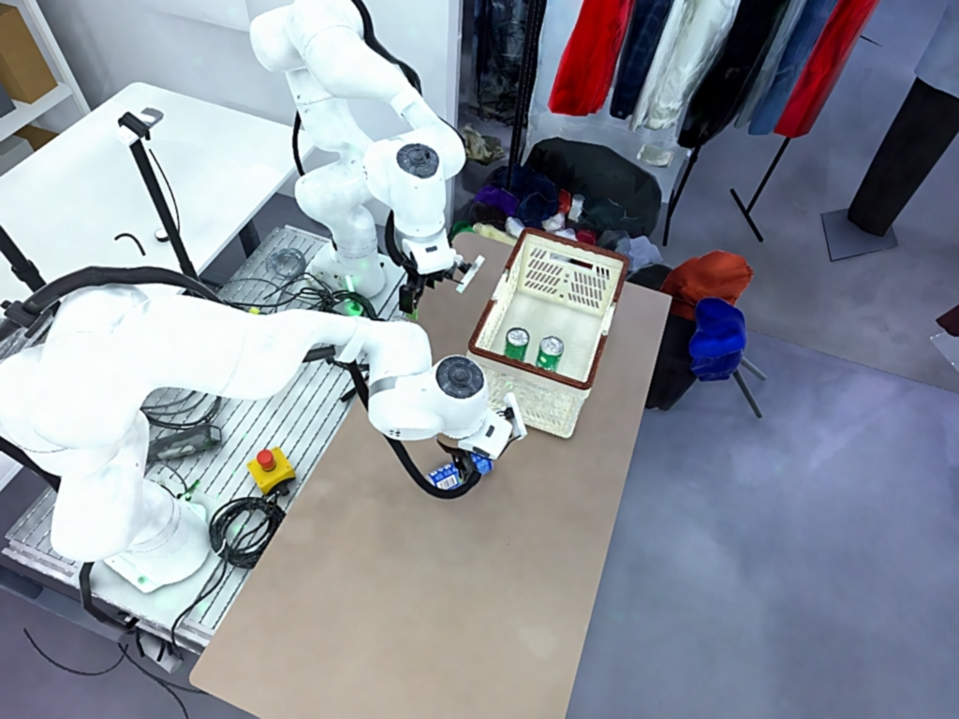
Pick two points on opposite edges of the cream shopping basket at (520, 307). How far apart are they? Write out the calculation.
True span ≈ 25.3 cm
Edge pixels: (484, 309), (603, 349)
Span in pixels = √((603 − 484)² + (349 − 309)²) = 126 px
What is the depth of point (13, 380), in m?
0.70
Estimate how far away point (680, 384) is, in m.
2.23
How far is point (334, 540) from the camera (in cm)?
113.6
